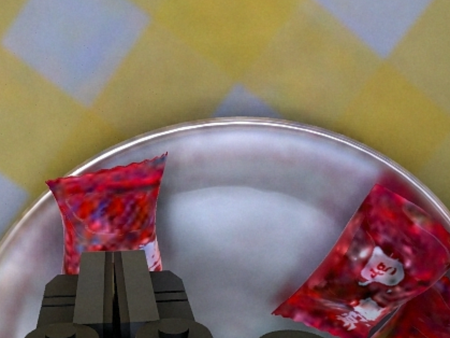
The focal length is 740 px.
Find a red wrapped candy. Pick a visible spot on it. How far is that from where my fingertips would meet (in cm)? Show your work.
Where the fingertips would meet: pixel (114, 306), depth: about 15.5 cm
Red wrapped candy: pixel (342, 287), depth: about 18.7 cm
Forward = object depth - fingertip depth = 18.7 - 15.5 = 3.2 cm
Right of the fingertips: about 5.7 cm
Down from the fingertips: about 0.2 cm
Distance = sqrt(forward^2 + right^2 + down^2) = sqrt(3.2^2 + 5.7^2 + 0.2^2) = 6.5 cm
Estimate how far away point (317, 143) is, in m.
0.18
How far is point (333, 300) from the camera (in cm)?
19.0
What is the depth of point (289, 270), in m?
0.20
